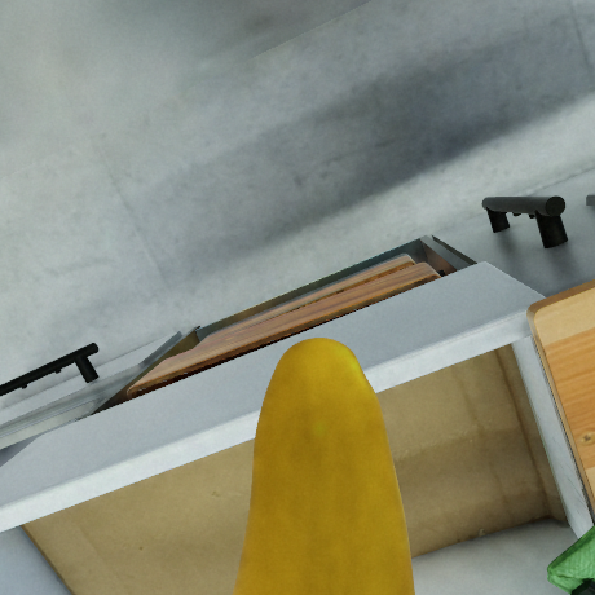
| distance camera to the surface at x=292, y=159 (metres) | 0.80 |
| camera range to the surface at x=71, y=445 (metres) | 0.37 |
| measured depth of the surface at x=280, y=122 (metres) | 0.80 |
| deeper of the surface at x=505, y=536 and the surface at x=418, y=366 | surface at x=505, y=536 |
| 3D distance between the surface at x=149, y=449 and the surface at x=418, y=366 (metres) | 0.14 |
